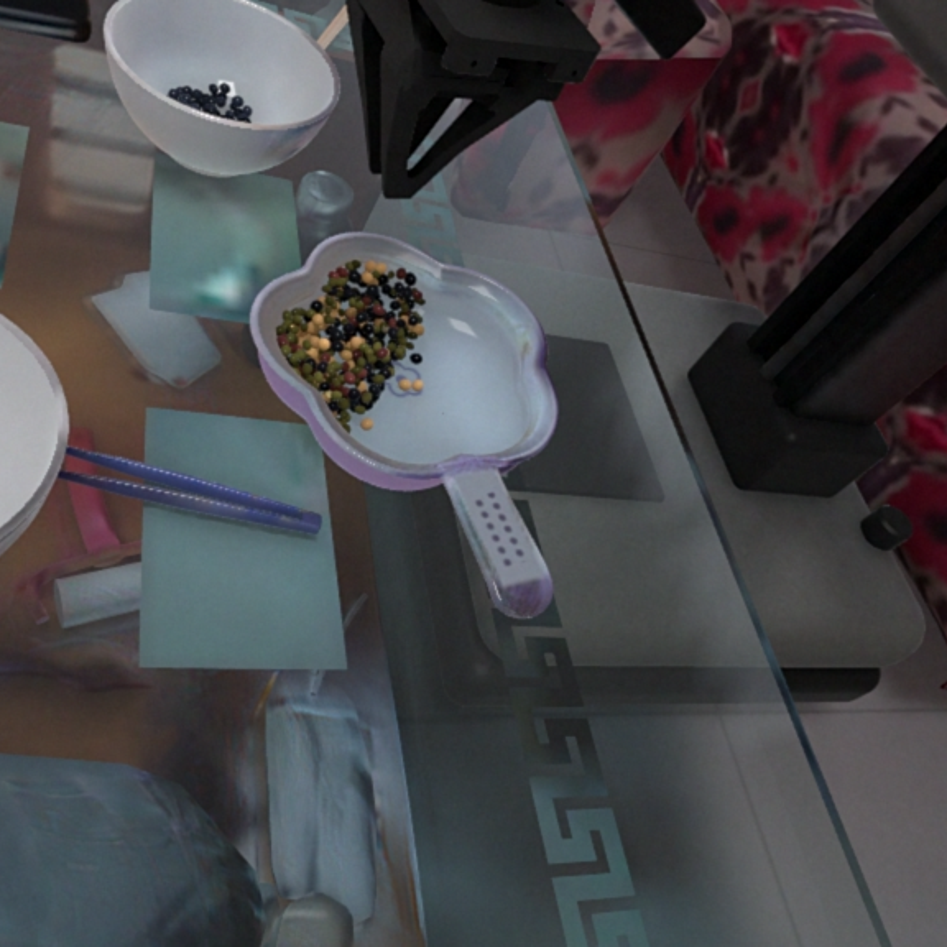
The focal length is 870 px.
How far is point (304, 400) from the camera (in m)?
0.381
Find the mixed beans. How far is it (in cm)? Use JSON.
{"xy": [367, 357], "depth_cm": 42.5}
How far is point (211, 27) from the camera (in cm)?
48.6
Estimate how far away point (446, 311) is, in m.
0.459
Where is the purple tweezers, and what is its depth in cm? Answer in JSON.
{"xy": [163, 497], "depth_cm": 34.2}
